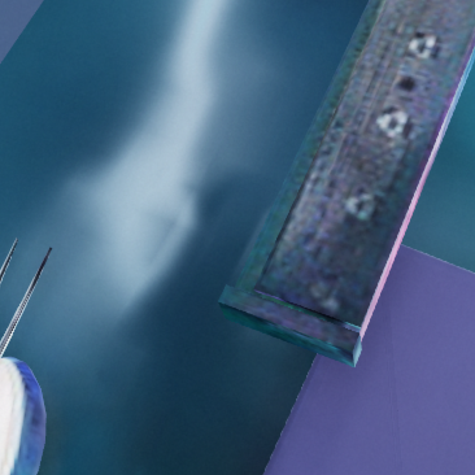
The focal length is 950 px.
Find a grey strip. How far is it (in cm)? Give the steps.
Position in the image: (365, 105)
Edges: (336, 69), (452, 115)
Apparent size = √((452 - 336)² + (115 - 69)²) = 125 px
True size ≈ 3.8 cm
Distance = focal length · true size / apparent size = 950 · 3.8 / 125 = 28.9 cm
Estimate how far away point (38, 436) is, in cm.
32.5
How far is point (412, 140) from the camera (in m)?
0.278
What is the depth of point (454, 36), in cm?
29.3
